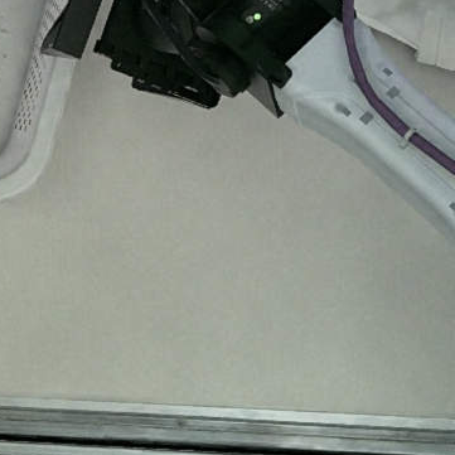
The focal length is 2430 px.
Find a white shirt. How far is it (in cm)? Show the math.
Position in the image: (443, 49)
Endpoints: (433, 65), (445, 22)
Size in pixels = sqrt((445 - 433)^2 + (65 - 22)^2) = 45 px
True size ≈ 3.3 cm
Depth = focal length * true size / size in pixels = 2430 * 3.3 / 45 = 178.2 cm
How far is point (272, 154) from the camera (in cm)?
176.4
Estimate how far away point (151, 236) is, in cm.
175.4
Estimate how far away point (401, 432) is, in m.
1.748
